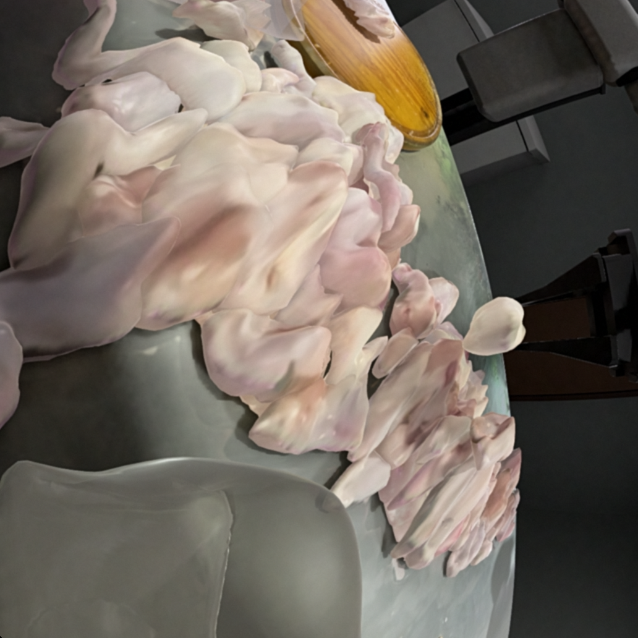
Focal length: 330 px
> Estimate the distance between the camera and pixel column 460, row 182. Give it in centimeters. Roughly is fine. Spell it out.
Forty-five centimetres.
> What is the depth value of the oval chicken wing at column 489, row 329 in centimeters? Roughly is fine. Spell it out.
Seventeen centimetres.
> distance from camera to pixel column 341, row 118 in centimeters? Roughly is fine. Spell it out.
Twenty-five centimetres.
> depth of pixel column 89, row 73
Give it in centimeters. Roughly is fine. Spell it out.
Twelve centimetres.
> how far away is pixel column 233, row 41 from the oval chicken wing at column 489, row 329
Give it in centimeters. Roughly is fine. Spell it out.
Twenty-five centimetres.
> Tell me which of pixel column 233, row 41 and pixel column 173, row 55 sits nearer to the lens.
Pixel column 173, row 55.
